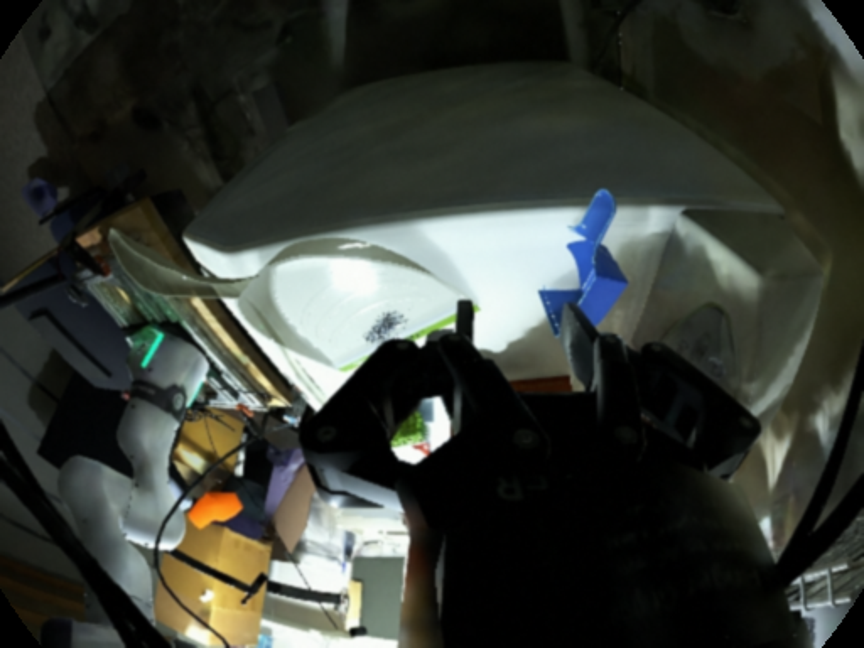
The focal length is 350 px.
the blue scoop at (599, 296) lateral position vs fingertips: Right 79mm
the surface at (226, 225) horizontal offset from tool tip: Left 292mm
end effector to the blue scoop at (599, 296) axial: 79mm
Image vertical correction to aim the gripper at the surface at (426, 137): Up
the clear plastic dustpan at (301, 307) L-R distance from jaws: Left 192mm
axial distance tip to the clear plastic dustpan at (301, 307): 150mm
vertical error from the gripper's centerline to the surface at (723, 257), wrist view: Up 30mm
